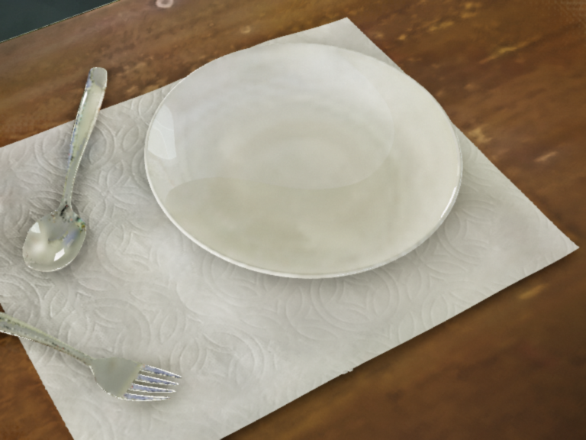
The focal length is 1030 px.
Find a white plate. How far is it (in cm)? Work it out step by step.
Pixel: (363, 137)
Opposite edges: (144, 160), (462, 160)
Size in pixels = 462 − 144 = 318 px
Actual size ≈ 22.0 cm
Depth = focal length × actual size ÷ size in pixels = 1030 × 22.0 ÷ 318 = 71.3 cm
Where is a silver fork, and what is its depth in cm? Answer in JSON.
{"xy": [120, 370], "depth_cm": 62.9}
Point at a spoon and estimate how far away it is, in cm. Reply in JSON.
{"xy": [59, 244], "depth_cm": 68.8}
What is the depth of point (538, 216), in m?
0.722
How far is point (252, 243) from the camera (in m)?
0.685
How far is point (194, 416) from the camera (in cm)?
61.0
